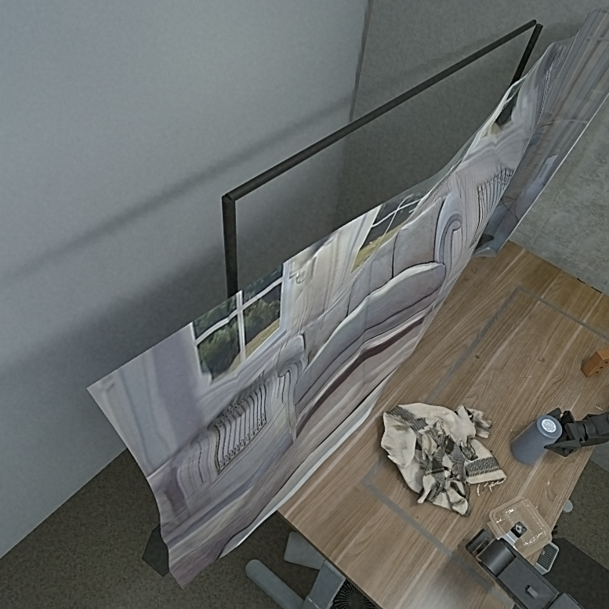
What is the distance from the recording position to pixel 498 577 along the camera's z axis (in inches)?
39.34

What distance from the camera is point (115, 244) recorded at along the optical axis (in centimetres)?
163.9

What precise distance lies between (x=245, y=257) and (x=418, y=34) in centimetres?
111.5

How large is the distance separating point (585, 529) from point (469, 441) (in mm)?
1274

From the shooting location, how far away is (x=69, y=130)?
132.8cm

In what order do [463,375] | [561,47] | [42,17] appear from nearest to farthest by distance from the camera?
[42,17]
[561,47]
[463,375]

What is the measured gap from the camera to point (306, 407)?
1192mm

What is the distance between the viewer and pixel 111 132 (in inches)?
56.22

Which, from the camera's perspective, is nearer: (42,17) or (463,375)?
(42,17)

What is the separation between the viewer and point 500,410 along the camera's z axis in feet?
5.11

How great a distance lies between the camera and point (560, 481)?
1.42 m

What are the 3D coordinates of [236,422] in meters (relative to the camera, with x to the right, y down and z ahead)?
(-0.119, 0.208, 0.891)

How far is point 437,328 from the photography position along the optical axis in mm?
1757

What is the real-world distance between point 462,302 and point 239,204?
3.111 ft

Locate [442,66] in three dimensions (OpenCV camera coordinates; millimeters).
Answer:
(524, -898, 1941)

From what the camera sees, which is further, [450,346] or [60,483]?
[60,483]

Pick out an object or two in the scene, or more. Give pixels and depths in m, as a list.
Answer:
- blue-gray cup [548,432]: 1.333 m

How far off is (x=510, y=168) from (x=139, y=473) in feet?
6.19
